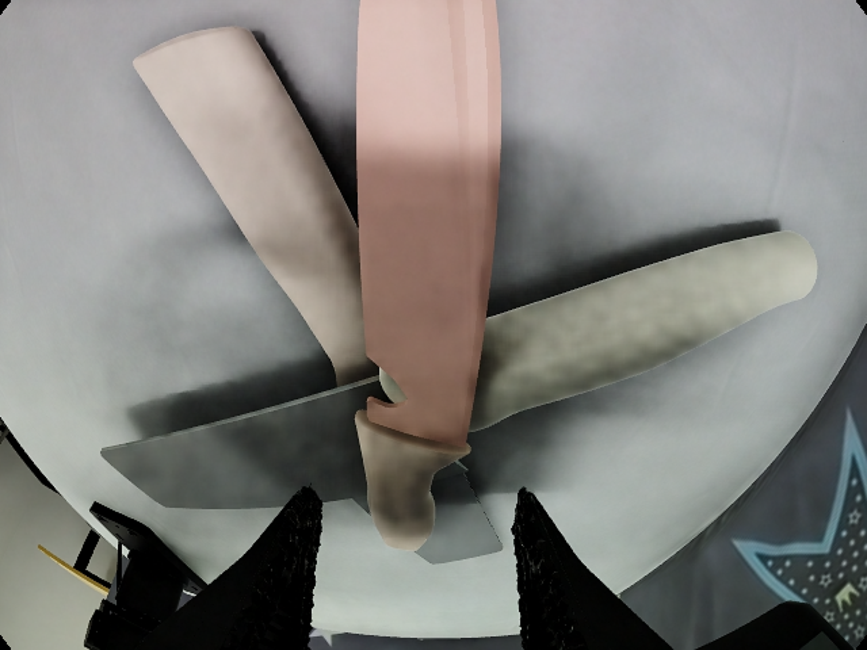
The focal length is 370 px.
> Tell me the sideways offset of the grey bladed knife at (262, 144) relative to the end effector. Reply in plain English.
Lining my fingers up with the grey bladed knife at (262, 144) takes a sideways move of 2.7 cm left.
> Approach-axis distance from fingertips to the spot at (217, 56), please. Reply in plain English.
Moving straight along its axis, the tool tip reaches the level of the spot at (217, 56) after 0.7 cm.
> how far to the spot at (562, 123) from the fingertips
Reply in plain English.
The distance separating the spot at (562, 123) from the fingertips is 11.4 cm.
> In the direction the gripper is pointing, how far off is the grey bladed knife at (262, 144)? Reply in plain English.
Counting only the direction the gripper points, the grey bladed knife at (262, 144) is ahead of the jaw tips by 0.8 cm.
> Estimate the distance from the fingertips to the spot at (128, 251). Reply in plain English.
The gap between the jaw tips and the spot at (128, 251) is about 12.0 cm.
> Camera view: the spot at (217, 56) left or right of the gripper? Reply in plain English.
To line up with the spot at (217, 56), the gripper must shift left.
